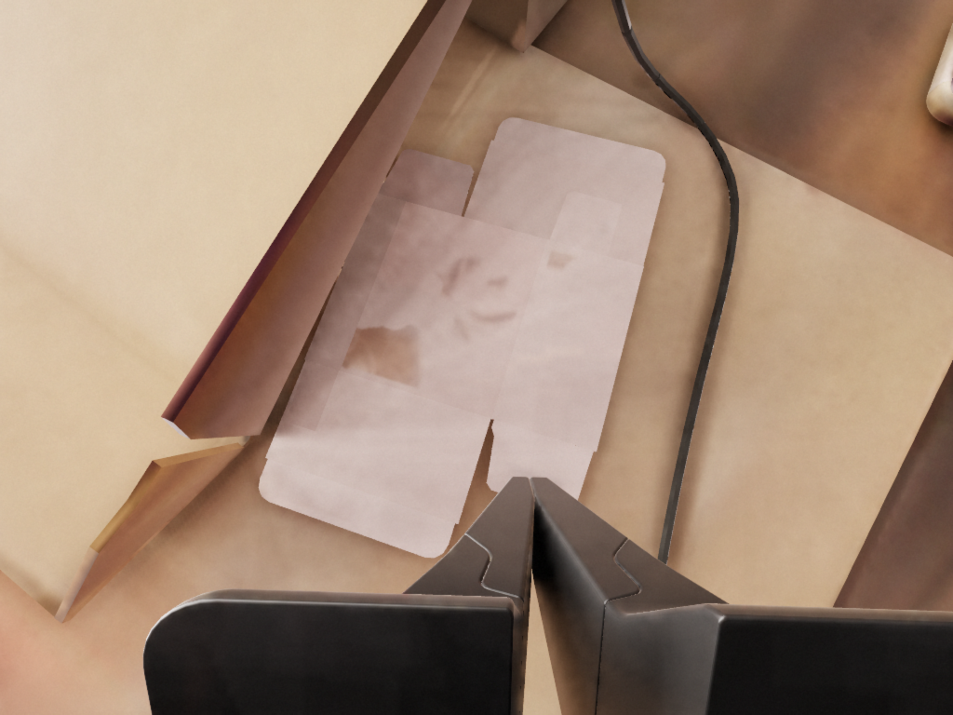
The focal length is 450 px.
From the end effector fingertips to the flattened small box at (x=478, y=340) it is 0.09 m.
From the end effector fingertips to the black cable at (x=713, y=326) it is 0.12 m.
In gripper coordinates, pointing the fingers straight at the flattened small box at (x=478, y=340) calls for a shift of 0.01 m left and 0.02 m up.
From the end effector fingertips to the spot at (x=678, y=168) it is 0.18 m.
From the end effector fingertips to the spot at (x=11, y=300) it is 0.24 m.
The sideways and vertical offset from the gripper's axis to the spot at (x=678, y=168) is 0.08 m right and 0.10 m up.
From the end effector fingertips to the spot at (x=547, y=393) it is 0.08 m.
